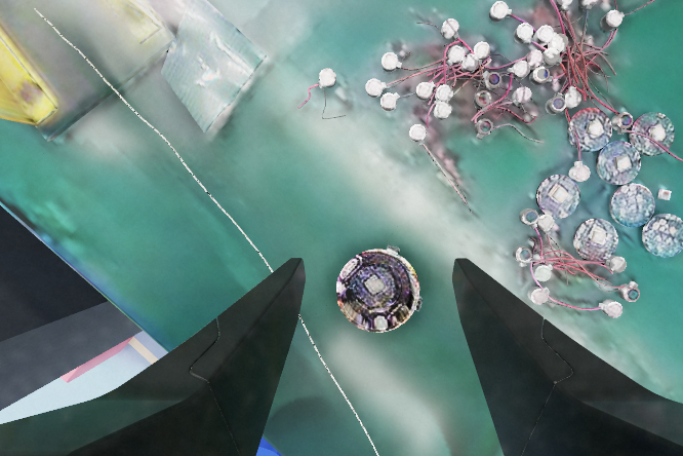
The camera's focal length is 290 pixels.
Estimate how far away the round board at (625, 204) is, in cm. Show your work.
Physical size ≈ 2.2 cm
Endpoints: (609, 204), (655, 204)
Size in pixels = 655 - 609 = 46 px
Depth = focal length × physical size / size in pixels = 290 × 2.2 / 46 = 13.9 cm
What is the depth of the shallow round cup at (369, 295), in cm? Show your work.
Physical size ≈ 3.8 cm
Endpoints: (343, 313), (412, 267)
Size in pixels = √((412 - 343)² + (313 - 267)²) = 83 px
Depth = focal length × physical size / size in pixels = 290 × 3.8 / 83 = 13.3 cm
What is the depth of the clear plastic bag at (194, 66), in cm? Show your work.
Physical size ≈ 4.2 cm
Endpoints: (173, 90), (233, 24)
Size in pixels = √((233 - 173)² + (90 - 24)²) = 89 px
Depth = focal length × physical size / size in pixels = 290 × 4.2 / 89 = 13.7 cm
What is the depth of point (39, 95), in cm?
13.4
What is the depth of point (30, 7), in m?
0.14
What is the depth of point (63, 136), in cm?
14.0
